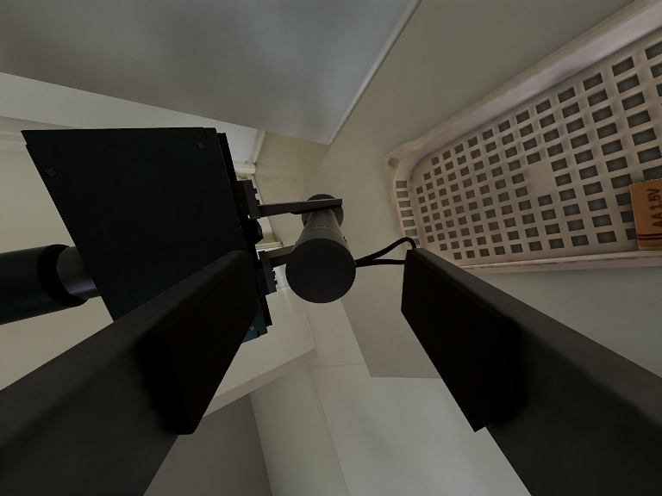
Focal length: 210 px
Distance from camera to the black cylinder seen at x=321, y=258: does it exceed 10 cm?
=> No.
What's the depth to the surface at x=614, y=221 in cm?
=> ~16.6 cm.
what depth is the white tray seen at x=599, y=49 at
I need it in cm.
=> ~15.5 cm.
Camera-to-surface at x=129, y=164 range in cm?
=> ~11.3 cm.
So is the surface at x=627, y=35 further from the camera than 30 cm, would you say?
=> No.
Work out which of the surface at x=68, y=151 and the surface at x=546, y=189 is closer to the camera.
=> The surface at x=68, y=151.
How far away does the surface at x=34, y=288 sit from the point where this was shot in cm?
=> ~11.0 cm.
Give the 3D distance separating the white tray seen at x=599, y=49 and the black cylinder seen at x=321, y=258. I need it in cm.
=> ~26.6 cm.
